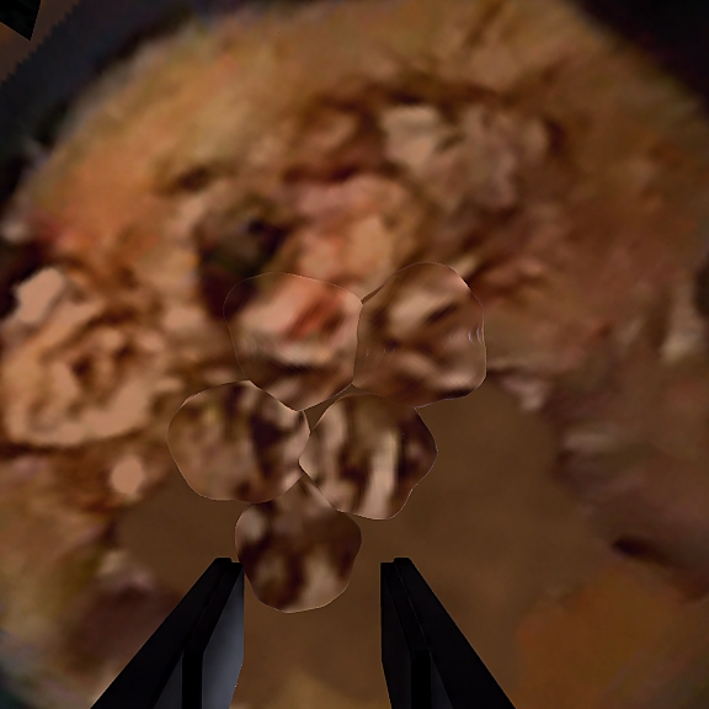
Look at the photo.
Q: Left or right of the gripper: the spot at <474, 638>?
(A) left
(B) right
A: (B) right
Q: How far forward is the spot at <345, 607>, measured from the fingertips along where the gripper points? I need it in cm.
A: 0.6 cm
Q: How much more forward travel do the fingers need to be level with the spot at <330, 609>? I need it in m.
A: 0.006 m
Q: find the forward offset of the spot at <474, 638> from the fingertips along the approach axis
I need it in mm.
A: 5 mm
